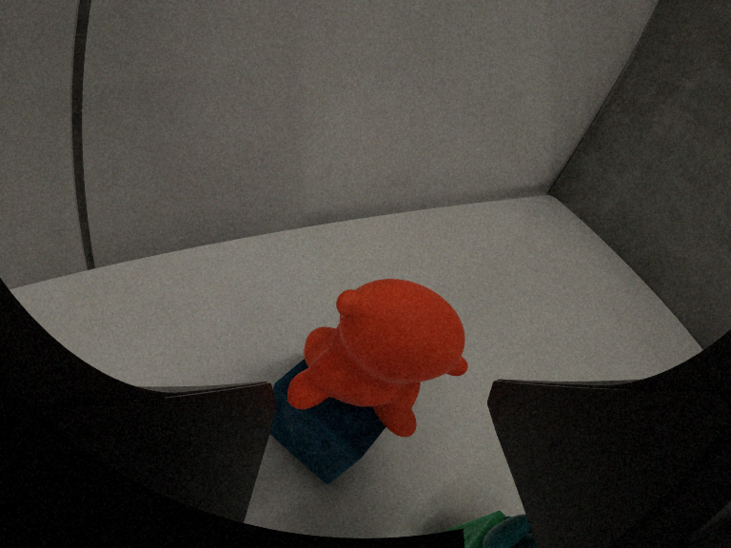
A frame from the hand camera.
[request] distance from camera to the point at 586,285? Measure in millimetres. Don't use digits.
[reply] five hundred twenty-three millimetres
[request] Measure how far the point at 378,146 and the orange toy @ 404,334 are from each other. Measure in millimetres. Don't use digits.
[reply] two hundred fifty-seven millimetres
[request] What's the depth of the point at 378,146 in this frame? Measure in millimetres. Don't use digits.
[reply] three hundred thirty-eight millimetres
[request] The orange toy @ 404,334 is how far from the camera? Measure in millimetres. Don't use digits.
[reply] one hundred twenty-three millimetres
[request] camera-to-point at 553,338 minus camera-to-point at 329,454? Measure in millimetres. Don't use digits.
[reply] two hundred eight millimetres
